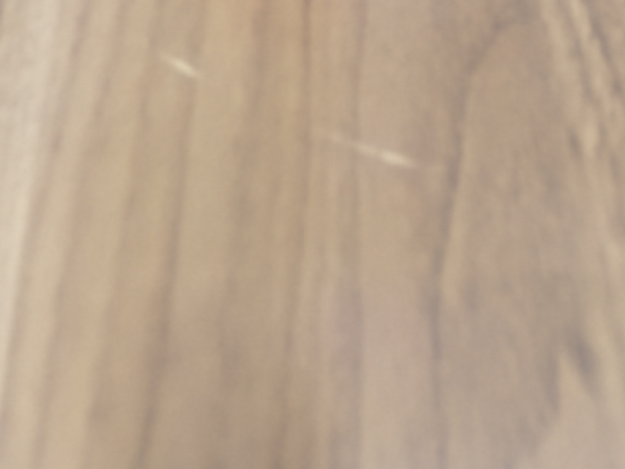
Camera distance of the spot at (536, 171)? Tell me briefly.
Somewhere near 17.3 cm.
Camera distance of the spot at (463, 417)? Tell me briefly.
Somewhere near 15.2 cm.
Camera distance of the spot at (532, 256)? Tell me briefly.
Somewhere near 16.5 cm.
